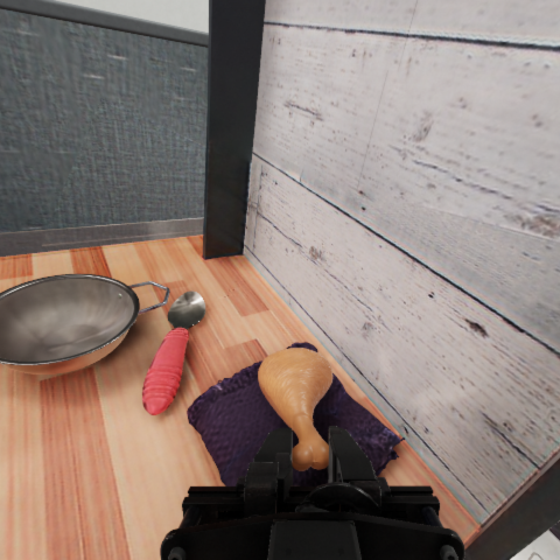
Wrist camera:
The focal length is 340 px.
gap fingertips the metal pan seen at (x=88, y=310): 0.217 metres.
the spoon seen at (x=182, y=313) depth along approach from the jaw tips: 0.126 metres.
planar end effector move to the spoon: Left: 0.112 metres / up: 0.055 metres.
